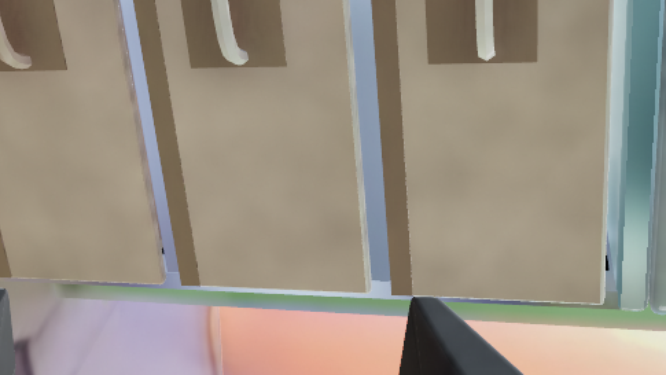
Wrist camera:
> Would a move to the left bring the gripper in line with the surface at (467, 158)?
no
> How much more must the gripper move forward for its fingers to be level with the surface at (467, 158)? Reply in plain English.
Around 96 millimetres to go.
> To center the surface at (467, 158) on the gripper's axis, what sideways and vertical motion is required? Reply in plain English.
The gripper should go 55 millimetres to the right and 40 millimetres down.
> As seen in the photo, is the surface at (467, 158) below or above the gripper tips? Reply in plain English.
In the photo, the surface at (467, 158) is above the gripper tips.
